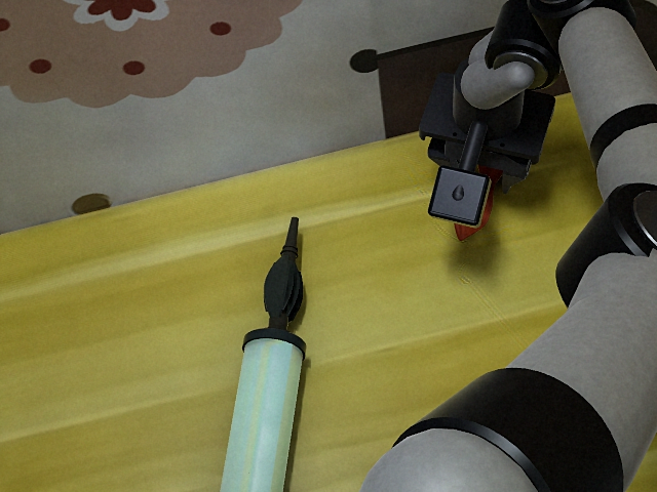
> Do you think pixel (309, 22) or pixel (363, 160) is closer to the camera?
(A) pixel (363, 160)
(B) pixel (309, 22)
(B)
> So how far away from us is pixel (127, 57) in this picture?
(A) 104 centimetres
(B) 31 centimetres
(C) 56 centimetres
(D) 192 centimetres
(A)
> how far away is pixel (303, 483) from the camera in this shot
(A) 223 centimetres
(B) 106 centimetres
(B)
> Would pixel (91, 359) be more than 70 centimetres from the camera in this shot?
(A) Yes
(B) No
(A)
> Could you estimate how far pixel (406, 408) is from the camera?
(A) 24 centimetres
(B) 233 centimetres
(C) 109 centimetres
(D) 51 centimetres
(C)
> What's the depth to pixel (443, 38)?
(A) 112 centimetres
(B) 69 centimetres
(C) 43 centimetres
(A)
> What is the true 3D distance from pixel (309, 22) to pixel (127, 57)?
(A) 14 centimetres
(B) 9 centimetres
(C) 6 centimetres
(A)
